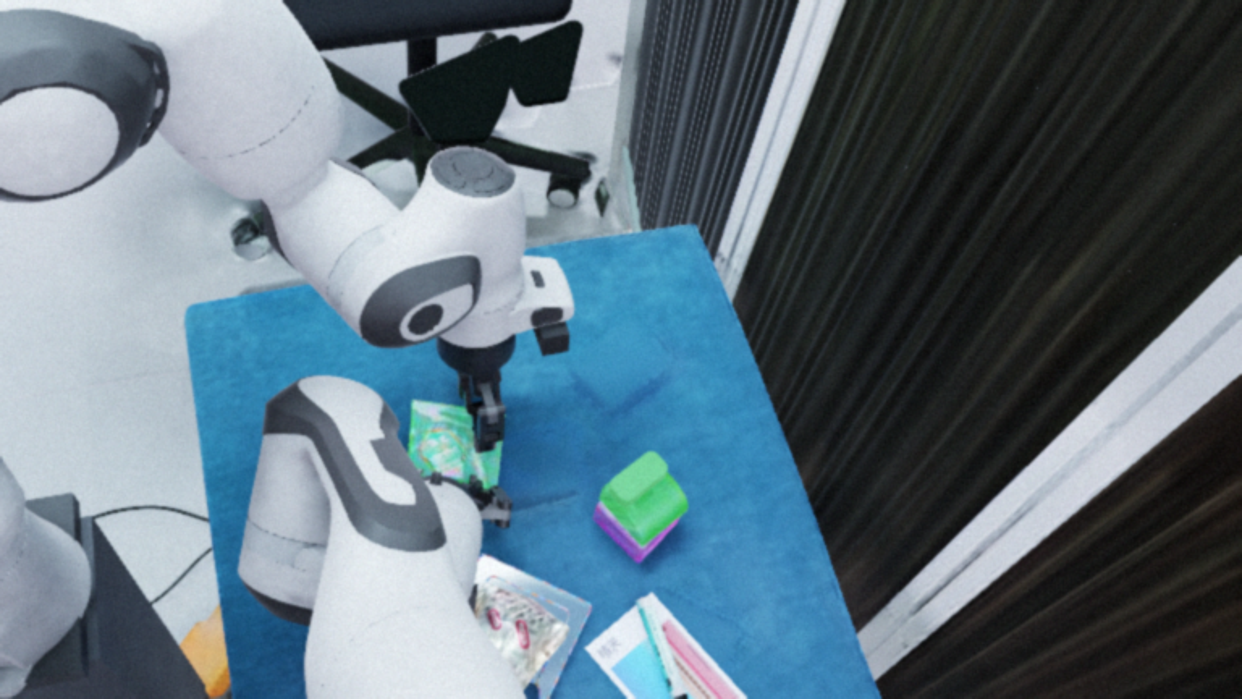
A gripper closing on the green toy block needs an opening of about 3 in.
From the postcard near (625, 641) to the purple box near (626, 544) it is 4 in.
